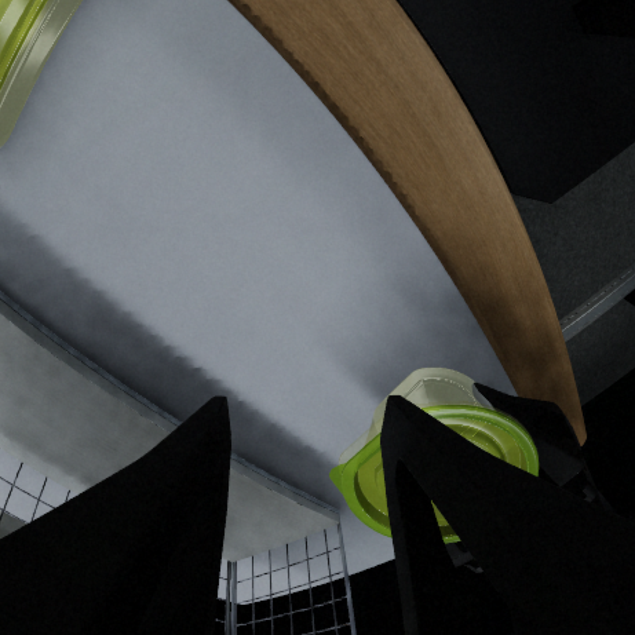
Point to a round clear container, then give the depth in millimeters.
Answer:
(435, 380), 218 millimeters

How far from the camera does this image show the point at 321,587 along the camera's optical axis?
1.153 metres

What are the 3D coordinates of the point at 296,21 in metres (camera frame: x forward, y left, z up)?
(0.160, 0.007, 0.141)

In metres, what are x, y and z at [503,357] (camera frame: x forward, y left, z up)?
(0.302, -0.147, -0.031)

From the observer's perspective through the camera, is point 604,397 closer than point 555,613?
No

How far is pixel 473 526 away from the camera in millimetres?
46

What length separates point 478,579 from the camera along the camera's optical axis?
0.910 m

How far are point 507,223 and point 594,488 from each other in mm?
172

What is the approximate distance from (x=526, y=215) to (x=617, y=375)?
93.7 centimetres

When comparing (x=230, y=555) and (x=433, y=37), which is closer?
(x=230, y=555)

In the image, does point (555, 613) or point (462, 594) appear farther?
point (462, 594)

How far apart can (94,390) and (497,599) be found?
1107 millimetres

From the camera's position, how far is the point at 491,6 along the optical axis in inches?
17.00

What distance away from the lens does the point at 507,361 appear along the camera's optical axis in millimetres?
305

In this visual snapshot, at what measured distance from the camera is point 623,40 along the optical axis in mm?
451

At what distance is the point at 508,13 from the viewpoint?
437 mm

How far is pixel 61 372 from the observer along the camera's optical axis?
214 millimetres

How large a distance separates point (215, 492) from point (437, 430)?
0.044m
